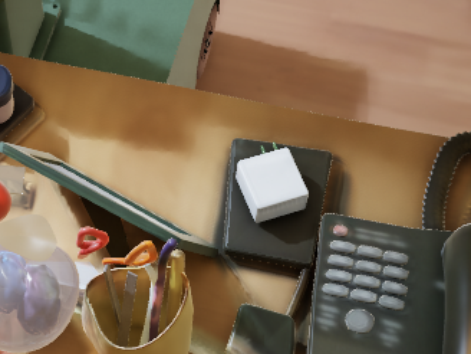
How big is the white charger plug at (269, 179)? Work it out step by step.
True size ≈ 6.1 cm
Edges: (259, 155), (284, 214)
Size in pixels = sqrt((284 - 259)^2 + (214 - 155)^2) = 64 px
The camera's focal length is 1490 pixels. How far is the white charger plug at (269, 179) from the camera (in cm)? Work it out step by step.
Distance from the camera = focal length * true size / size in pixels = 1490 * 6.1 / 64 = 142.0 cm
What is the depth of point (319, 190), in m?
1.437
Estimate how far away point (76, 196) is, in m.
1.461
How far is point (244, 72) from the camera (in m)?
2.486
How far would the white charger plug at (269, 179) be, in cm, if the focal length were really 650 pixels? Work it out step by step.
Distance from the camera = focal length * true size / size in pixels = 650 * 6.1 / 64 = 62.0 cm
